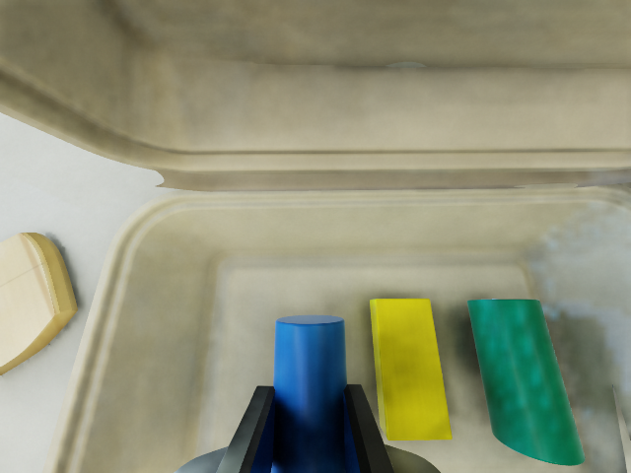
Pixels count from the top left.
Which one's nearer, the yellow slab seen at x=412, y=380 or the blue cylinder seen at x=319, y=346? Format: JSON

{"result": "blue cylinder"}

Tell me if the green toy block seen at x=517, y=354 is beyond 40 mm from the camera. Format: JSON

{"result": true}

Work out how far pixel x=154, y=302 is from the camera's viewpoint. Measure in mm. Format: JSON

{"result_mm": 100}

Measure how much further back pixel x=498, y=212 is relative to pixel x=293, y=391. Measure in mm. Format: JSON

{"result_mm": 34}

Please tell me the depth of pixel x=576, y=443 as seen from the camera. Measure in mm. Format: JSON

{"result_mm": 80}

